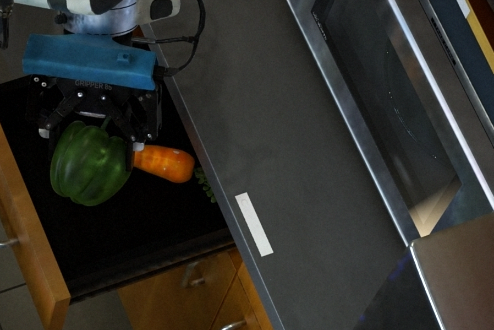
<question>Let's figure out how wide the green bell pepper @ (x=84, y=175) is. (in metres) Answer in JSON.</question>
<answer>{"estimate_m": 0.08}</answer>
